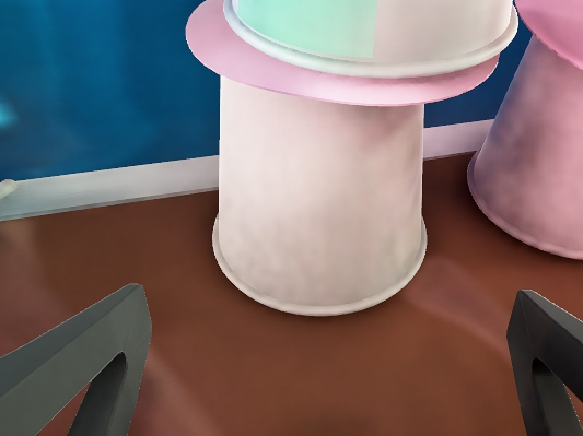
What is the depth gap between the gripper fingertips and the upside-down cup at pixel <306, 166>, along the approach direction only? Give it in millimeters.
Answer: 23 millimeters
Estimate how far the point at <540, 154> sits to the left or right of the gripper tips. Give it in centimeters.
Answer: right 6.4 centimeters
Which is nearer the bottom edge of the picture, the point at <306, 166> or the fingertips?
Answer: the fingertips
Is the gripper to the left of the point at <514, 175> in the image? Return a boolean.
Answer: true
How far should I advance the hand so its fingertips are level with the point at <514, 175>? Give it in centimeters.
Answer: 6.2 centimeters
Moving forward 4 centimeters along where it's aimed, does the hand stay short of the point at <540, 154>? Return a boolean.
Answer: true
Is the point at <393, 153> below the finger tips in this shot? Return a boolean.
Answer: false
